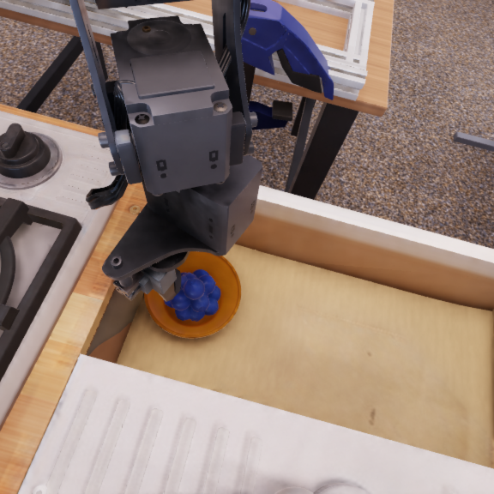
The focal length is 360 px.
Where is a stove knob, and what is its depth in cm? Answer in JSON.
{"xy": [14, 145], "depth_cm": 22.9}
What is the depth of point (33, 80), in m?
1.033
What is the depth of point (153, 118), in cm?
9.6
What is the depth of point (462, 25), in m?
1.428
